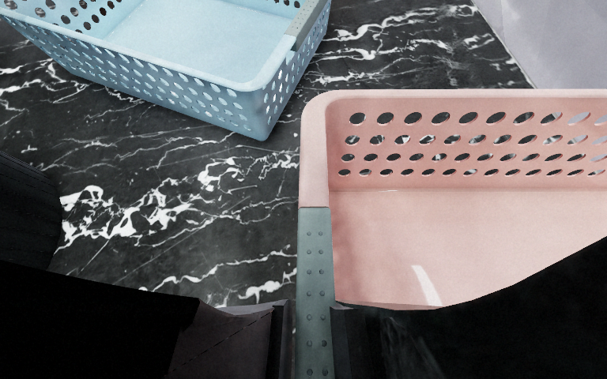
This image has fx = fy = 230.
[request] Point (154, 35) or the pink basket at (468, 230): which one is farther away from the camera?
[reply] point (154, 35)
[request] Point (113, 31) or point (131, 59): which one is farther away from the camera?
[reply] point (113, 31)
[request] Point (160, 193) or point (277, 65): which one is farther away from the camera?
[reply] point (160, 193)
[request] What depth would a depth sensor at the camera report for point (289, 62)? I need it in cm. Number only.
[reply] 21.5
[request] Depth to point (179, 148), please. I need it in cm. Number only.
[reply] 24.0
[request] How far is point (160, 193) from the pink basket at (468, 230)? I need it in cm. Number only.
[reply] 26.5
